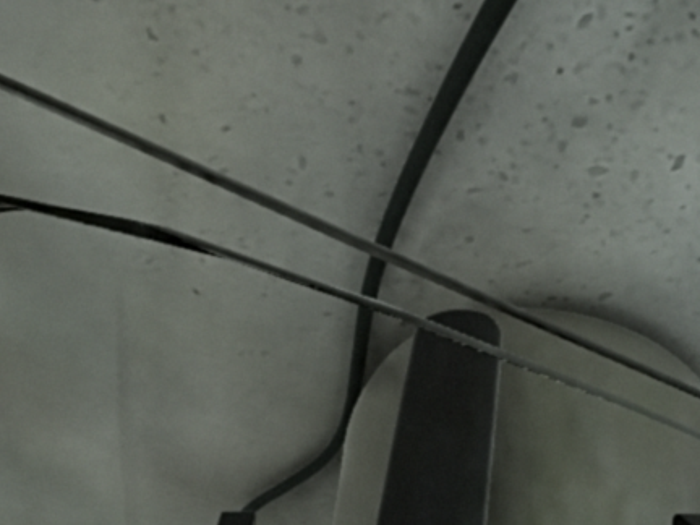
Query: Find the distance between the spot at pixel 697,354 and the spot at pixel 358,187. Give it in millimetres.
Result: 142
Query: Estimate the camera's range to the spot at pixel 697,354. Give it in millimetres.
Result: 281
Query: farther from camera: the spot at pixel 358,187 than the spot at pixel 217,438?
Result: No.
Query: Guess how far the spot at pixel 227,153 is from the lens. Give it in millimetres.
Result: 277
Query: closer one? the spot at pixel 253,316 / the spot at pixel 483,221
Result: spot at pixel 483,221
